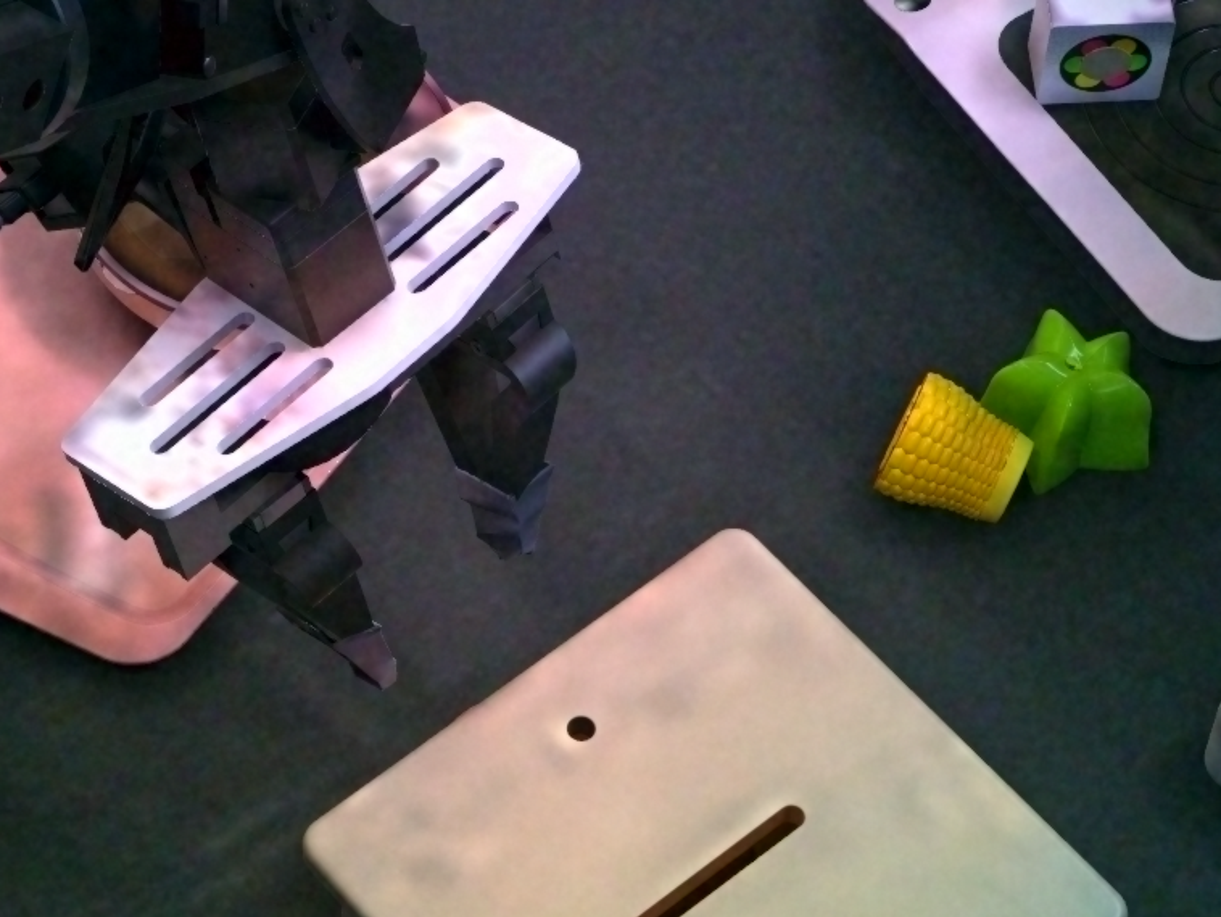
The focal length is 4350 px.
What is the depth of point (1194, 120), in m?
1.31
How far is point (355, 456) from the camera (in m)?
1.29
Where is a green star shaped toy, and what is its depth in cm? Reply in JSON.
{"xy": [1076, 416], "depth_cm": 126.3}
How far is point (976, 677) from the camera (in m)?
1.25
